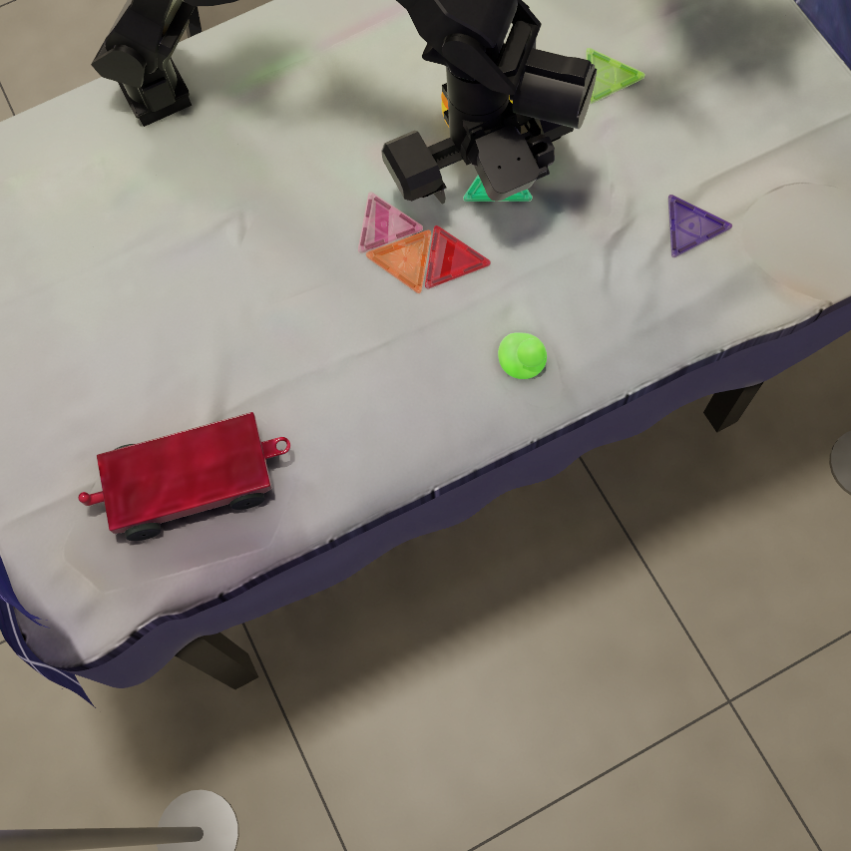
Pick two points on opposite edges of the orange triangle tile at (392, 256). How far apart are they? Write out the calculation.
True size ≈ 6.4 cm
Edge pixels: (366, 252), (426, 262)
Size in pixels = sqrt((426 - 366)^2 + (262 - 252)^2) = 61 px
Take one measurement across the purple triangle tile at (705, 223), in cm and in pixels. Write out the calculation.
True size ≈ 6.2 cm
Edge pixels: (669, 226), (730, 222)
Size in pixels = sqrt((730 - 669)^2 + (226 - 222)^2) = 61 px
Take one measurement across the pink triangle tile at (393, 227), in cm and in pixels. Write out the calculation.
True size ≈ 5.9 cm
Edge pixels: (363, 222), (418, 232)
Size in pixels = sqrt((418 - 363)^2 + (232 - 222)^2) = 56 px
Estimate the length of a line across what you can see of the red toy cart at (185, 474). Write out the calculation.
True size ≈ 7.8 cm
Edge pixels: (173, 434), (196, 512)
Size in pixels = sqrt((196 - 173)^2 + (512 - 434)^2) = 81 px
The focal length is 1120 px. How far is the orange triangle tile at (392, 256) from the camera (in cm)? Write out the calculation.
Depth = focal length * true size / size in pixels = 1120 * 6.4 / 61 = 117.5 cm
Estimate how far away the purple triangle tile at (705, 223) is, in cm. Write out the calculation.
Depth = focal length * true size / size in pixels = 1120 * 6.2 / 61 = 113.8 cm
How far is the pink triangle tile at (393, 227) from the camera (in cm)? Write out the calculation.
Depth = focal length * true size / size in pixels = 1120 * 5.9 / 56 = 118.0 cm
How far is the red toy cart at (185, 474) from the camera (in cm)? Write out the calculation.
Depth = focal length * true size / size in pixels = 1120 * 7.8 / 81 = 107.9 cm
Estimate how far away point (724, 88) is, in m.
1.23
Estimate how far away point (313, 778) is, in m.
1.66
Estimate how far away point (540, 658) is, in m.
1.72
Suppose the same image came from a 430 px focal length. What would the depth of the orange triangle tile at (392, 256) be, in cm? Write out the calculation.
Depth = focal length * true size / size in pixels = 430 * 6.4 / 61 = 45.1 cm
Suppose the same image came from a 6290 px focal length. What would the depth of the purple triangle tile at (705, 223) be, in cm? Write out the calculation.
Depth = focal length * true size / size in pixels = 6290 * 6.2 / 61 = 639.3 cm
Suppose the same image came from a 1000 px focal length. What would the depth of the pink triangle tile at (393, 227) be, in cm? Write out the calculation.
Depth = focal length * true size / size in pixels = 1000 * 5.9 / 56 = 105.4 cm
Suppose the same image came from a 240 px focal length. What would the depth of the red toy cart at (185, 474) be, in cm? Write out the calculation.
Depth = focal length * true size / size in pixels = 240 * 7.8 / 81 = 23.1 cm
